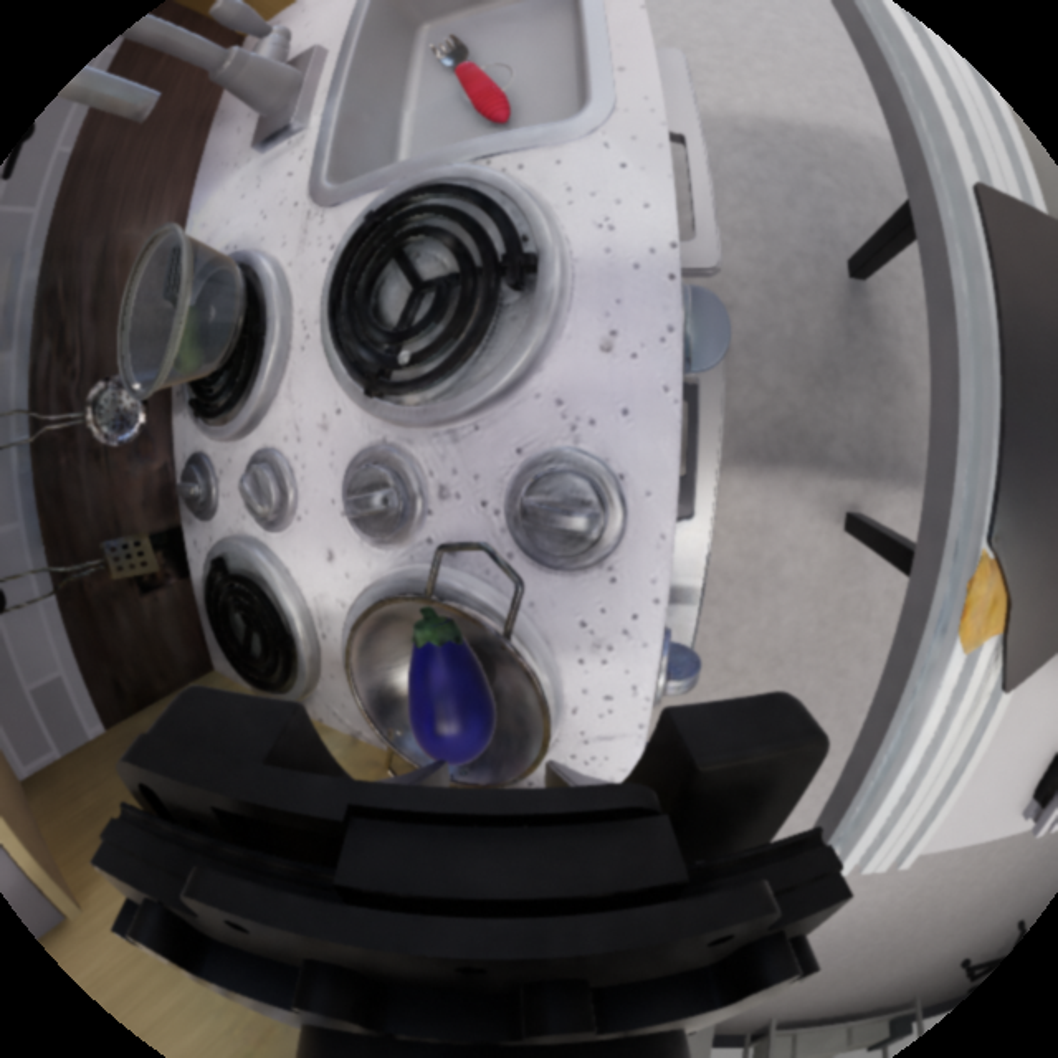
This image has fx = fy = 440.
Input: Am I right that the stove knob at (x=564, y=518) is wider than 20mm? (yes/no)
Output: Yes.
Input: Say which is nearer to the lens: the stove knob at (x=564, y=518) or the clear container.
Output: The stove knob.
